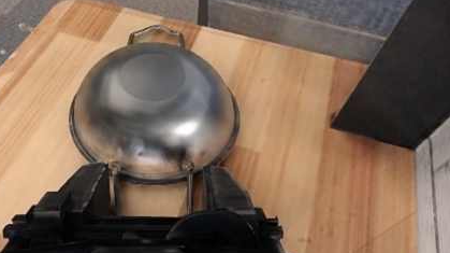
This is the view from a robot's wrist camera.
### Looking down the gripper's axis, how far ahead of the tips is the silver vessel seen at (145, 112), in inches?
0.4in

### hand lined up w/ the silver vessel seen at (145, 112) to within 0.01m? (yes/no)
no

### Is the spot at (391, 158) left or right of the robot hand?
right

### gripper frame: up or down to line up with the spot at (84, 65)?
up

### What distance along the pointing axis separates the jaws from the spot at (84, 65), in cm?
7.5cm

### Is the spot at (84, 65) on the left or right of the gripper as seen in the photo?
left

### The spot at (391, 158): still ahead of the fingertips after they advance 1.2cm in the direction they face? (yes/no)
yes

